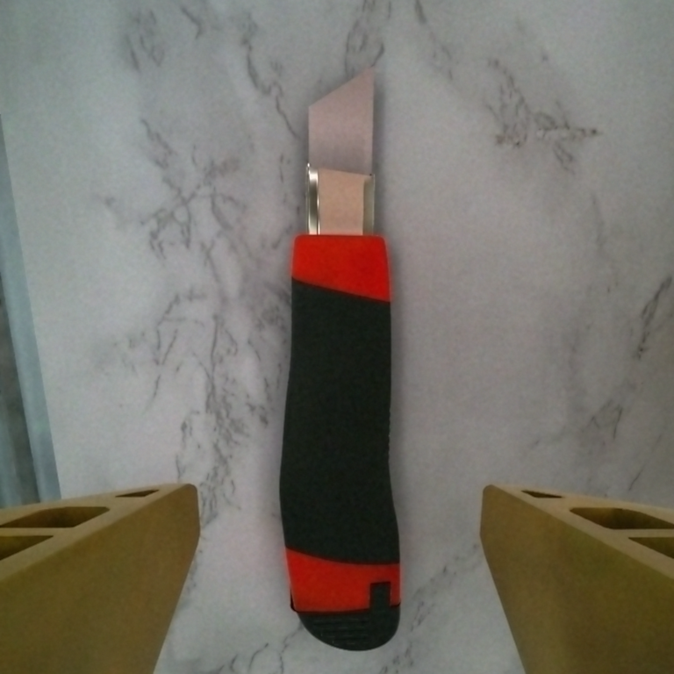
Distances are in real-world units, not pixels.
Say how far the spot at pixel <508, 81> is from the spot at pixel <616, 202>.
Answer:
roughly 2.1in
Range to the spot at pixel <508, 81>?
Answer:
Close to 4.6in.
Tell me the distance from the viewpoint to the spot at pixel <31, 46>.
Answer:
The spot at pixel <31, 46> sits about 4.2in away.
